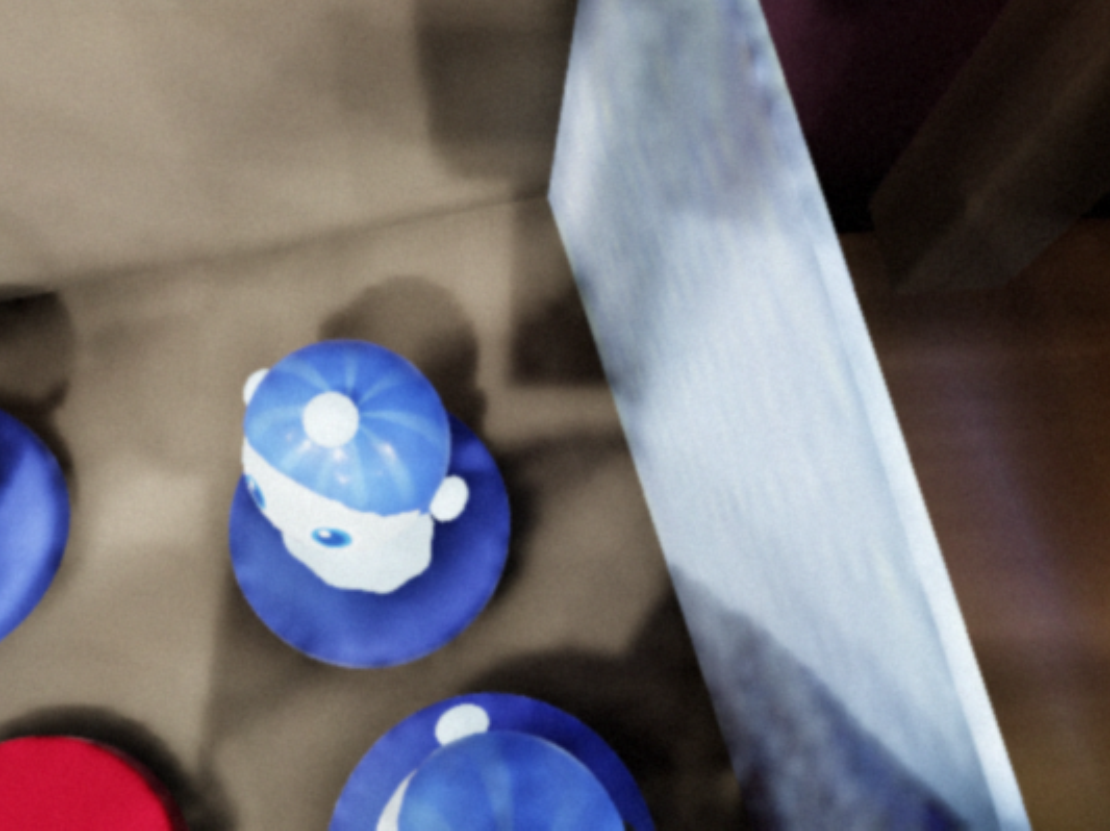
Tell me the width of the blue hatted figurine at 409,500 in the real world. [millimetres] ~44 mm
